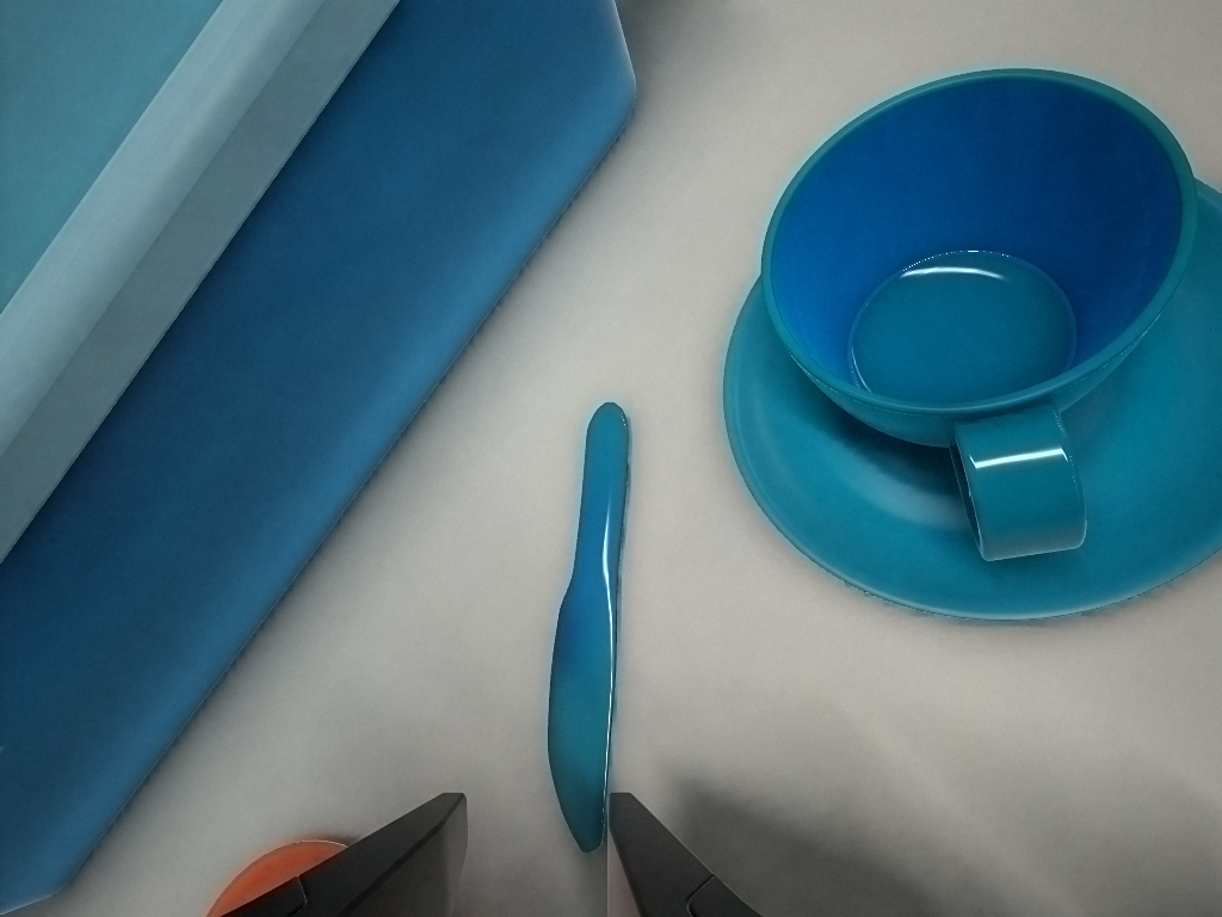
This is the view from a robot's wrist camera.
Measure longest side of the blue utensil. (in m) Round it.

0.10 metres

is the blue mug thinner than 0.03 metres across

nope

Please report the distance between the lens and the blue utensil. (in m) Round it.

0.15 metres

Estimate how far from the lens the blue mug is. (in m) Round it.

0.14 metres

